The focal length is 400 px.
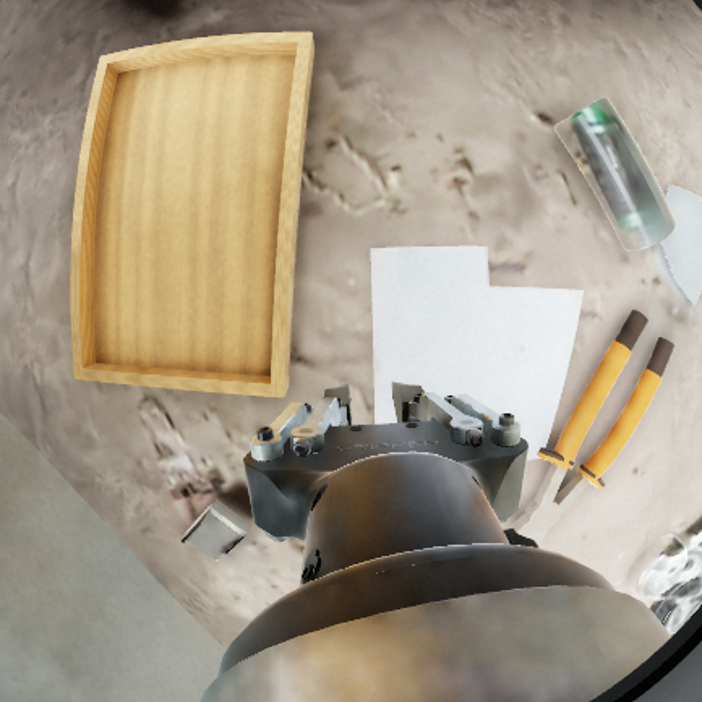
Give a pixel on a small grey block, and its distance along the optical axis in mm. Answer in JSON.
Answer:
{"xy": [224, 526], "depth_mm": 262}

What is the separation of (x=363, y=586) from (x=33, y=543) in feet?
0.684

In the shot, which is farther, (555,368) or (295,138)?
(555,368)

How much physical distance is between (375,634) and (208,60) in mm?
300

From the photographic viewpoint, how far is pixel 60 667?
106mm

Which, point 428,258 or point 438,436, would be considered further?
point 428,258

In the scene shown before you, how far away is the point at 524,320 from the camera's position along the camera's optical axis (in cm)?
24.9

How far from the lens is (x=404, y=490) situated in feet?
0.249

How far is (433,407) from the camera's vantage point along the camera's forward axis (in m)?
0.146

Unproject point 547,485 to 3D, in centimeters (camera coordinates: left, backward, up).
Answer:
(-14.7, -26.1, -9.9)

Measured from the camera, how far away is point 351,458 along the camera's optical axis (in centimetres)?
11.9

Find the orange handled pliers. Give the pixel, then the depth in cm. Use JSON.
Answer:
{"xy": [540, 513], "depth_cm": 26.2}

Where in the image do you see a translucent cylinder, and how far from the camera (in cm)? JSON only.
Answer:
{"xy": [620, 158], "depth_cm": 19.4}

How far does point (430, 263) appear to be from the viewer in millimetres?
243

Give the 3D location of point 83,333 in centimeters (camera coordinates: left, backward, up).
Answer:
(17.9, -22.6, 1.4)

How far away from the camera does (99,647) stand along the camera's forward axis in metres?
0.134

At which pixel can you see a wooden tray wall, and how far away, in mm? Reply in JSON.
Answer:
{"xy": [143, 54], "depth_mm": 188}

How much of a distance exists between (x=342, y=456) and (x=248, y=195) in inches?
6.98

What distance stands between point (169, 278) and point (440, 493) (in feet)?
0.728

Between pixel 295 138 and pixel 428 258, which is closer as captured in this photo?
pixel 295 138

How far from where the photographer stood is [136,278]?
0.234m
